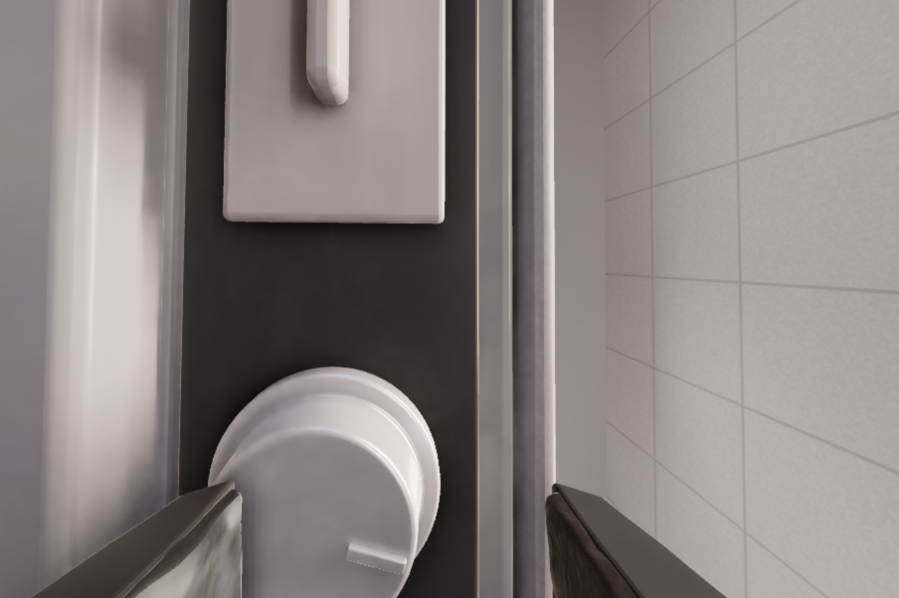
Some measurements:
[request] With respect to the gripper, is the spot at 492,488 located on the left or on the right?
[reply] right
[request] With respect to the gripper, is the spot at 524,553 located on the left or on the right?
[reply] right
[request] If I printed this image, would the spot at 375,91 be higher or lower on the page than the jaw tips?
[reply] higher
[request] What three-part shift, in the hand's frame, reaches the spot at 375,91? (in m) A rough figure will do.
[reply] 0.01 left, then 0.09 up, then 0.02 forward
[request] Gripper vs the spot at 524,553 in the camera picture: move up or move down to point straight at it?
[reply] down
